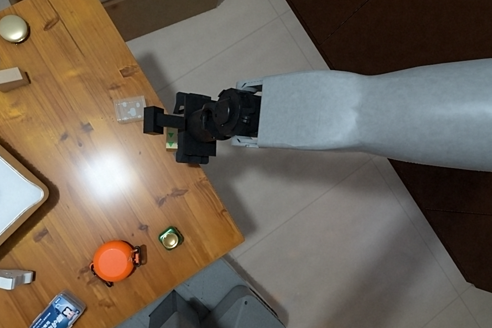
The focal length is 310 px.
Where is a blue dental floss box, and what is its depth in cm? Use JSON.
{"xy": [58, 311], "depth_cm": 59.4}
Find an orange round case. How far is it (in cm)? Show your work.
Location: (117, 255)
Opposite edges: (95, 276), (130, 247)
Size in pixels = sqrt((130 - 95)^2 + (276 - 247)^2) = 45 px
Real size ≈ 8.7 cm
Distance = focal length * real size / size in pixels = 310 * 8.7 / 45 = 59.9 cm
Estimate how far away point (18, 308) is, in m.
0.613
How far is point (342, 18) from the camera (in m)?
1.194
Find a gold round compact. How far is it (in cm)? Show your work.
Location: (12, 33)
Opposite edges: (3, 38), (22, 19)
Size in pixels = sqrt((22 - 3)^2 + (38 - 19)^2) = 27 px
Real size ≈ 5.6 cm
Distance = focal length * real size / size in pixels = 310 * 5.6 / 27 = 64.3 cm
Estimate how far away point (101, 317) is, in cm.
63.3
